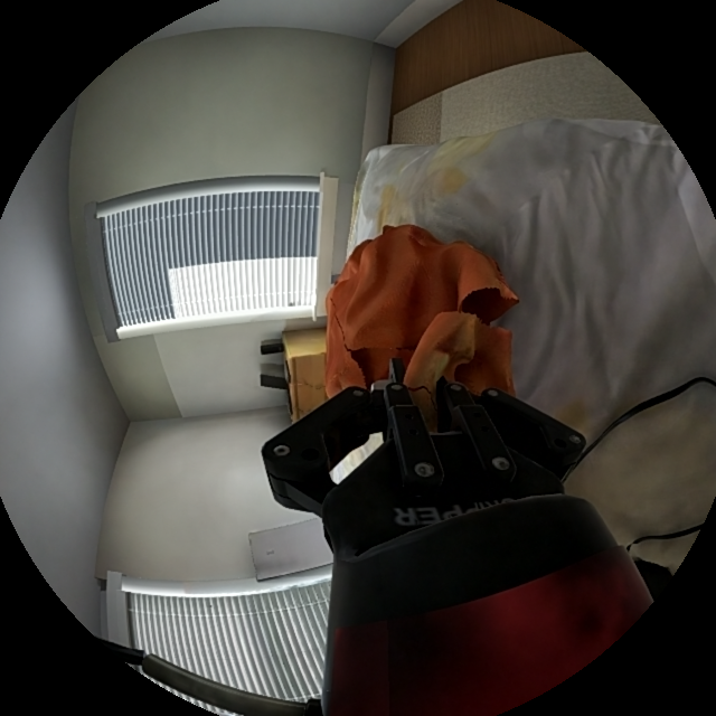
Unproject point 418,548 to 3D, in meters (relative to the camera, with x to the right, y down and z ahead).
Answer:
(0.010, 0.032, 0.035)

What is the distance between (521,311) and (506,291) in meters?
0.081

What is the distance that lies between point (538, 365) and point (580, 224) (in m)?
0.143

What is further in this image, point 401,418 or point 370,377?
point 370,377

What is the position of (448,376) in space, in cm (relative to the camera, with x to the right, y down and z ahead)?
(5.5, 1.1, 15.4)

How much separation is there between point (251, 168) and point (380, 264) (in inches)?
71.18

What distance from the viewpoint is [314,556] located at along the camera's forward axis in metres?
1.230

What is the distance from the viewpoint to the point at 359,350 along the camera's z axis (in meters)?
0.271

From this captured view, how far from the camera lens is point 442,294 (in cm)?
24.4

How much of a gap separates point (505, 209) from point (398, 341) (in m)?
0.185

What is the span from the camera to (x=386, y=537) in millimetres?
55

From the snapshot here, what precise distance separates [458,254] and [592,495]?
0.273 meters

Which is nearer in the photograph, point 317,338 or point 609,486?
point 609,486

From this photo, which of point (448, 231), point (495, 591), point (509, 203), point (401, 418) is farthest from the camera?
point (448, 231)

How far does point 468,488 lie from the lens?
6.9 cm

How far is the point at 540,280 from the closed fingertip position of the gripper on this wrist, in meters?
0.166

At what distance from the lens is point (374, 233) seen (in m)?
0.471

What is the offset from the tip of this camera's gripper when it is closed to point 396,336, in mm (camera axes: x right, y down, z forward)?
(3, -30, 81)

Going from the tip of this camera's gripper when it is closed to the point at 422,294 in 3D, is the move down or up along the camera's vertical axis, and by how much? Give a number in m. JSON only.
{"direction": "up", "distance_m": 0.070}

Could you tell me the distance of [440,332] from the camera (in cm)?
13.8

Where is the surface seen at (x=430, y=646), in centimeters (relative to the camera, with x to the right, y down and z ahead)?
(0.9, 3.8, 1.9)

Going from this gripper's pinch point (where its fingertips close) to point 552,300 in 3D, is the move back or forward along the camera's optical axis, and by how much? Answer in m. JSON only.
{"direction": "forward", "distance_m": 0.026}

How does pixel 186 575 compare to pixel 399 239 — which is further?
pixel 186 575

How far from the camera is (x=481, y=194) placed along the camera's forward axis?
239 mm

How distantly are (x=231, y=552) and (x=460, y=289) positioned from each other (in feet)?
6.053

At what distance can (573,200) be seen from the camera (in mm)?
144

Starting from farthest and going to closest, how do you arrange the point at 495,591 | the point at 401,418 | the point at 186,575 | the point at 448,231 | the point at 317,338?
the point at 317,338 → the point at 186,575 → the point at 448,231 → the point at 401,418 → the point at 495,591
